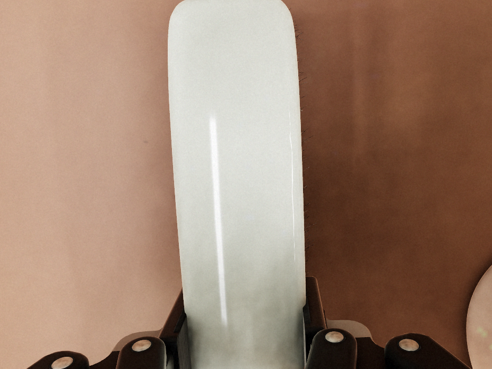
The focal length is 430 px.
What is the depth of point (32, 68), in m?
0.20
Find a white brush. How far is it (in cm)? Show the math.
Position in the image: (219, 131)
Endpoints: (174, 186), (302, 179)
Apparent span = sqrt((302 - 174)^2 + (186 - 179)^2) = 128 px
Real span: about 3.8 cm
Depth = focal length * real span / apparent span = 430 * 3.8 / 128 = 12.8 cm
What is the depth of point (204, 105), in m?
0.12
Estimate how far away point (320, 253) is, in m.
0.22
